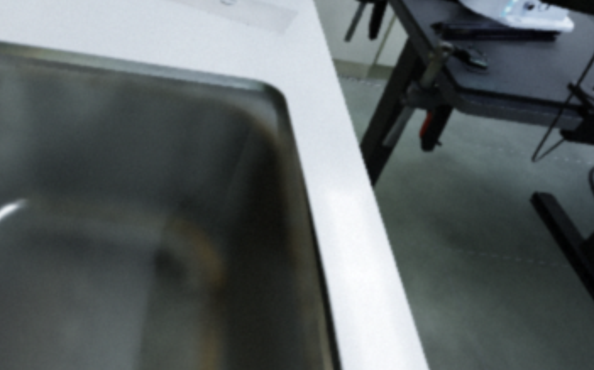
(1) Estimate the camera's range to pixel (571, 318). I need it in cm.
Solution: approximately 160.7 cm
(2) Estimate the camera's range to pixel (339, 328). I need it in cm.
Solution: approximately 30.4 cm
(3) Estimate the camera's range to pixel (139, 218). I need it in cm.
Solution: approximately 55.4 cm
